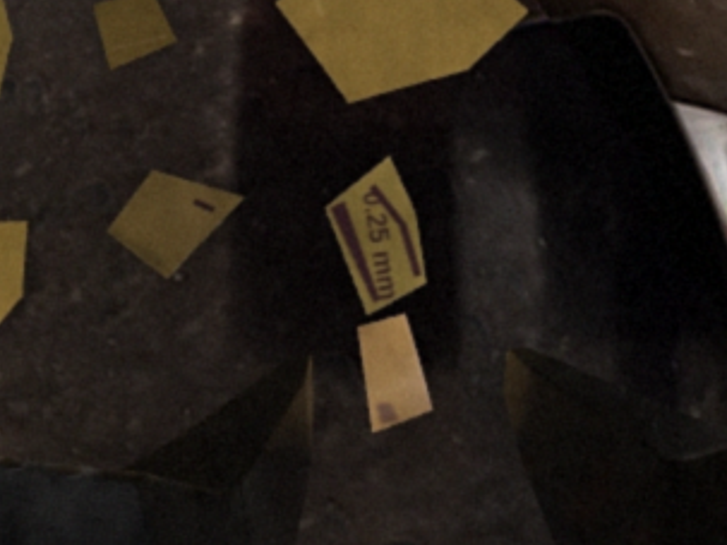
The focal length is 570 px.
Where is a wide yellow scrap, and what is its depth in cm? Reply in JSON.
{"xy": [394, 37], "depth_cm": 17.7}
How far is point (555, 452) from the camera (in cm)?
8.4
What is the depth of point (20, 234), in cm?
16.4
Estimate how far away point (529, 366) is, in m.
0.095
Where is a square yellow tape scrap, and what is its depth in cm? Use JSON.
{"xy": [128, 20], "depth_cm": 17.9}
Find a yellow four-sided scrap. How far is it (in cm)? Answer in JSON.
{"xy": [157, 219], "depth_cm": 16.5}
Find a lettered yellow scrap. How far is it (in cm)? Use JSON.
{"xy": [387, 272], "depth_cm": 16.3}
